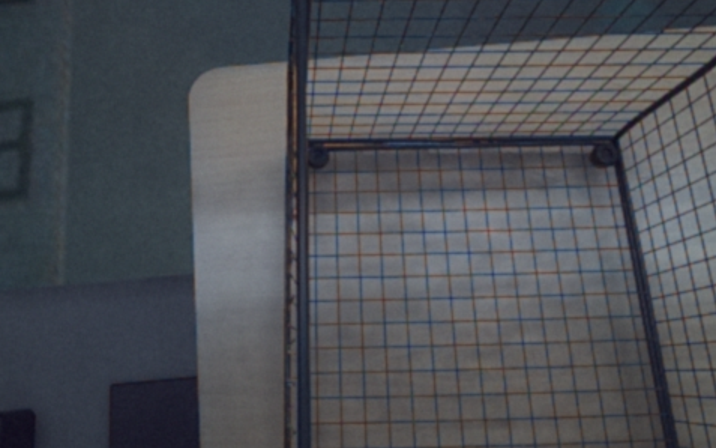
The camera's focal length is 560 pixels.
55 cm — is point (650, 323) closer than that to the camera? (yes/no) yes
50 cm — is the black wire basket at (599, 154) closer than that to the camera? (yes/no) yes
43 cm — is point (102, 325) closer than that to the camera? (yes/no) no
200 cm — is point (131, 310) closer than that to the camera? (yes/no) yes
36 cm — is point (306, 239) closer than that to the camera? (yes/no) yes
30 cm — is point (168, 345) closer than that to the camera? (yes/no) no
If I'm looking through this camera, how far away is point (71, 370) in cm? 68.8
